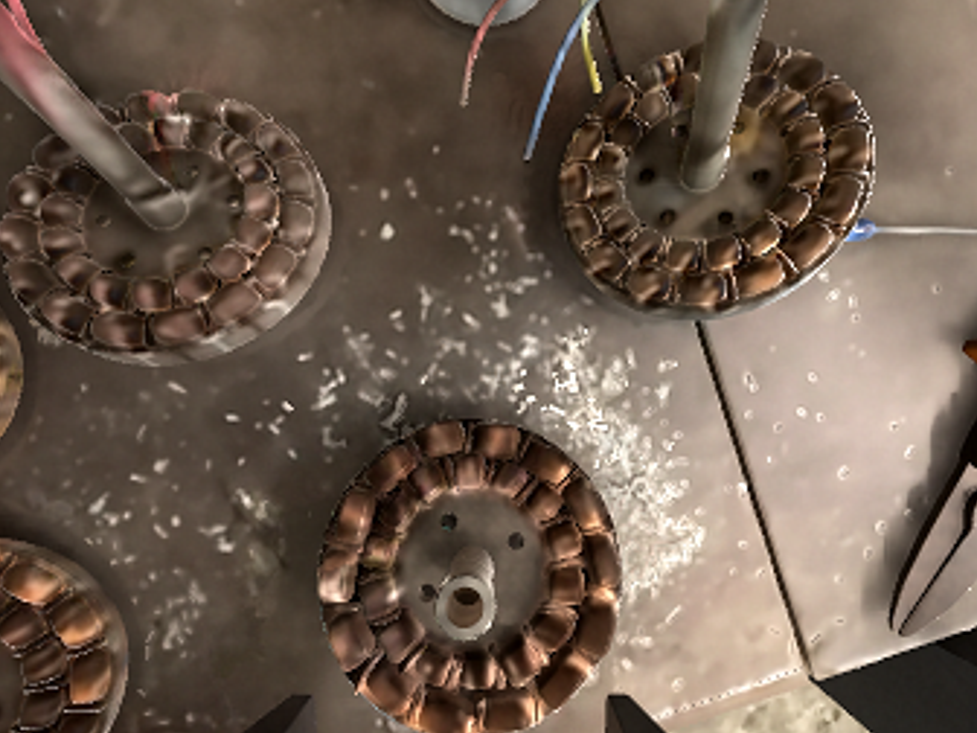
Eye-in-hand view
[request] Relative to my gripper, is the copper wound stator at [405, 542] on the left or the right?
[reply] Left.
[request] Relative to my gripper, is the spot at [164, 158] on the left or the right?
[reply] Left.
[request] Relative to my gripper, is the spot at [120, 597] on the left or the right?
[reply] Left.
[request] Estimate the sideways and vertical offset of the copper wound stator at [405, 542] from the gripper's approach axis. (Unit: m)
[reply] Left: 0.036 m, then down: 0.017 m.
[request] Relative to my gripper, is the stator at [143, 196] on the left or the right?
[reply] Left.
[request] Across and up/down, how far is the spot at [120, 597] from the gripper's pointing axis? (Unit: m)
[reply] Left: 0.196 m, then down: 0.062 m.
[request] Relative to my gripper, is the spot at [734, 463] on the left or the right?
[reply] Right.
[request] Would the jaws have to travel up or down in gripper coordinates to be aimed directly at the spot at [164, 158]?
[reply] Up.
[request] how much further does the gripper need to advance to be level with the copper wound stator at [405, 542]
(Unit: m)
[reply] 0.117 m.
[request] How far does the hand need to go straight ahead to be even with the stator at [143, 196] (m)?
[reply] 0.116 m.
